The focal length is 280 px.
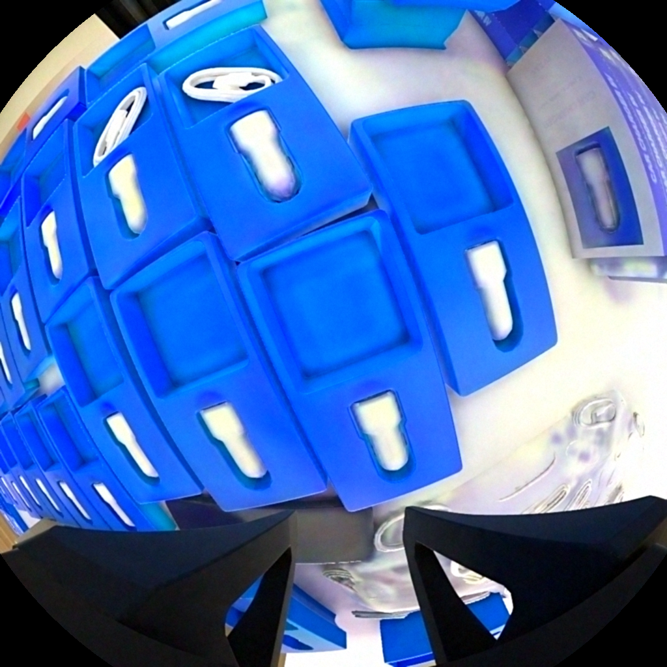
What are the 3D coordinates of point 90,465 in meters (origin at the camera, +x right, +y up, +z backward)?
(-0.223, -0.121, -0.161)

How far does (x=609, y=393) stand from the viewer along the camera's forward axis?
16.4 cm

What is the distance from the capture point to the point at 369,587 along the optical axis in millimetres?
180

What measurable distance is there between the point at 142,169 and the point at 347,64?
150 millimetres

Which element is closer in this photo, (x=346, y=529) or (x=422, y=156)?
(x=422, y=156)

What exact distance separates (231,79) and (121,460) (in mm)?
275

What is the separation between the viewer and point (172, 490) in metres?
0.150

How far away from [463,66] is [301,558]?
1.364 ft

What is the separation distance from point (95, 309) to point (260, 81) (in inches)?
7.70

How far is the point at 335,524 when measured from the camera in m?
0.168

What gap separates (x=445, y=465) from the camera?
5.74 inches

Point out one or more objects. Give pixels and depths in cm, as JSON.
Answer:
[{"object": "blue tray", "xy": [319, 338], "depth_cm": 15.3}, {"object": "white cord", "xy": [113, 129], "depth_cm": 11.6}]

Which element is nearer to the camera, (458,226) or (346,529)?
(458,226)

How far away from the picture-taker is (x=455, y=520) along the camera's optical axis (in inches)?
1.78

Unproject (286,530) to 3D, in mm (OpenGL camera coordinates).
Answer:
(-12, -51, -58)

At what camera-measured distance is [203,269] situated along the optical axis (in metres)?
0.146

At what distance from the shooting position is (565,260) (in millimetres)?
147
